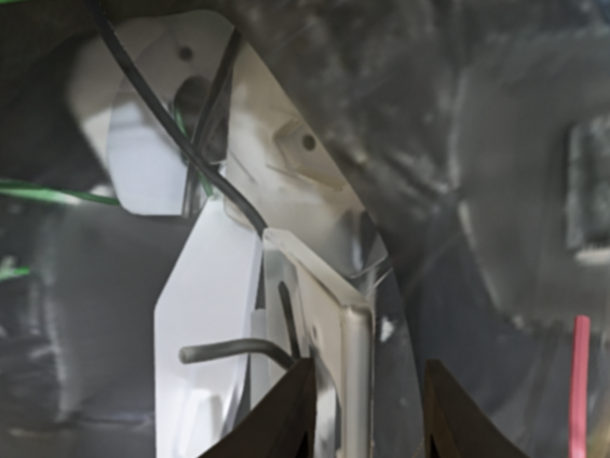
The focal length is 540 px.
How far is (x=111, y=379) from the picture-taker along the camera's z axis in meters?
0.27

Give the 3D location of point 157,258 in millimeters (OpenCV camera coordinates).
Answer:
(-63, 13, 243)

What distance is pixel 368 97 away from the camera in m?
0.11

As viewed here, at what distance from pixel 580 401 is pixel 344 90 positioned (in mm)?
78

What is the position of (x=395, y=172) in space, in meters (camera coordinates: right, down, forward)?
(0.020, -0.012, 0.118)

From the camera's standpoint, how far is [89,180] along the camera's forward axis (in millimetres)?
213

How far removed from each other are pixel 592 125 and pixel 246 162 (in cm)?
11.1

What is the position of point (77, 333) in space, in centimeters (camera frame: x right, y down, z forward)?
(-9.6, 4.5, 24.3)

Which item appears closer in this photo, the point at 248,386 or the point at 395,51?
the point at 395,51

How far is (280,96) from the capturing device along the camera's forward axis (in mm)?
172

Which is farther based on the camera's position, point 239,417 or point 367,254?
point 239,417

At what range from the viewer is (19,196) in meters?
0.19

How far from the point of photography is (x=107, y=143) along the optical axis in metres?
0.21

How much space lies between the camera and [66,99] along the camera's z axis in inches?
7.61

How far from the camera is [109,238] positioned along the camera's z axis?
22.9cm

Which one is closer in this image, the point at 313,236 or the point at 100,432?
the point at 313,236

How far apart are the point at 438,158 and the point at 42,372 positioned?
0.693ft

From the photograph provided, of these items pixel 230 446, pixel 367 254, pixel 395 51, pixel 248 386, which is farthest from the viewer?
pixel 248 386

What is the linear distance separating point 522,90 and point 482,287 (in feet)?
0.15

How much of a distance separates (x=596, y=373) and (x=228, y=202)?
0.433 ft

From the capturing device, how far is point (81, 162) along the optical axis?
207 millimetres

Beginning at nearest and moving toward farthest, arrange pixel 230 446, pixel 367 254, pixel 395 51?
pixel 230 446, pixel 395 51, pixel 367 254

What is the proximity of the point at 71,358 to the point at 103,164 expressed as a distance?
9.4 cm
